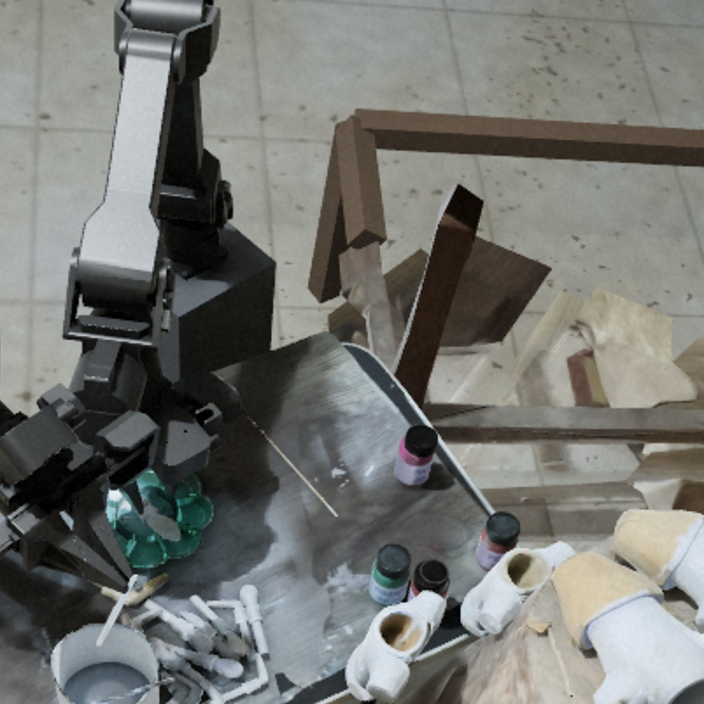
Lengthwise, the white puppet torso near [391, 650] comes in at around 4.5 inches.
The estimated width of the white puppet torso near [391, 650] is 1.8 inches.
